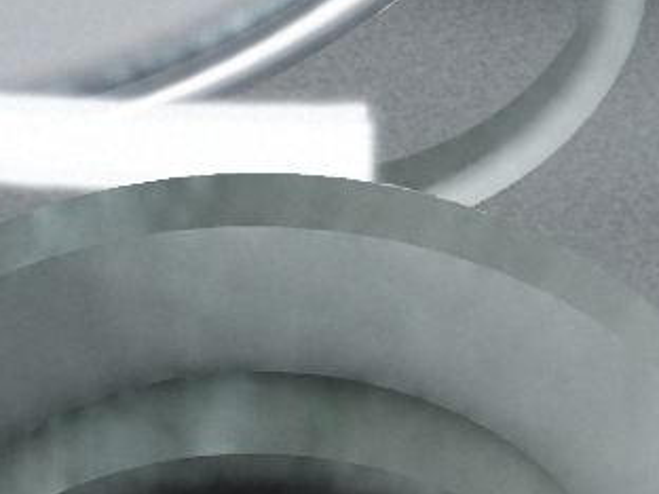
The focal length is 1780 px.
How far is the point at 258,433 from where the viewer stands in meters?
0.11

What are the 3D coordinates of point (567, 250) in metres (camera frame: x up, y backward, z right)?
(0.000, -0.111, 0.015)

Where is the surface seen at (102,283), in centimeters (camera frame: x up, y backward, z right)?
(-0.2, -10.9, -1.4)

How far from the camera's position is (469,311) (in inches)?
4.30

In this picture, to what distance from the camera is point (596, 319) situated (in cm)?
11.0

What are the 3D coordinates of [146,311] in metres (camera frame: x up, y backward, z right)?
(-0.004, -0.109, -0.011)

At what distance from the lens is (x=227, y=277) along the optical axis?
0.11 m

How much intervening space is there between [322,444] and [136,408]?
0.01 meters

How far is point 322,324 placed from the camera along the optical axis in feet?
0.36

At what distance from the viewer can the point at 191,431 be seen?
0.355ft

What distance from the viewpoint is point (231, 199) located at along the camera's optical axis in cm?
10.8

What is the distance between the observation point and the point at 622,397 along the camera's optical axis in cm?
11.3

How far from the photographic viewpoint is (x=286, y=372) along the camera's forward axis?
0.364ft

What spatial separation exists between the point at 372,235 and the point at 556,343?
1.4 centimetres
